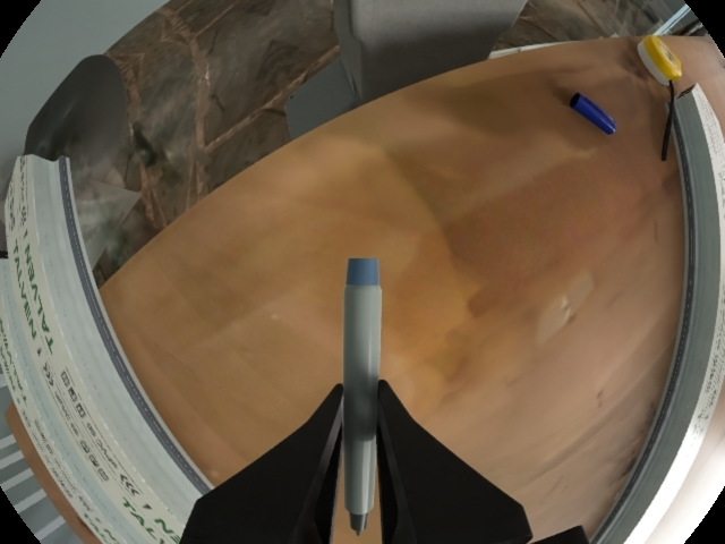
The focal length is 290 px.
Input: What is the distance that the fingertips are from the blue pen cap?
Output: My estimate: 9.4 in.
